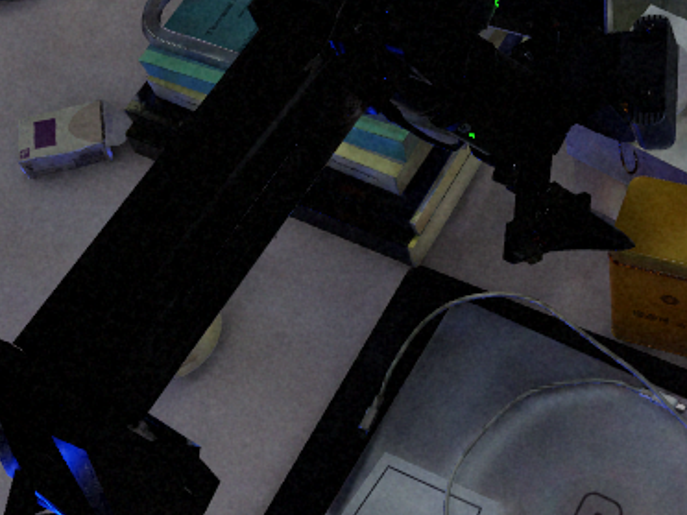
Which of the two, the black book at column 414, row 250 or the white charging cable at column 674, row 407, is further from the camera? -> black book
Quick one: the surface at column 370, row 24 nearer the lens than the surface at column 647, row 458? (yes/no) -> yes
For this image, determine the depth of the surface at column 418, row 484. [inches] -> 30.1
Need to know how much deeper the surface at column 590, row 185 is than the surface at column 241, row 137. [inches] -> 13.6
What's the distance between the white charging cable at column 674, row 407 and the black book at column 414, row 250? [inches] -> 9.2
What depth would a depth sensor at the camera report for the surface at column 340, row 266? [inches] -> 35.4
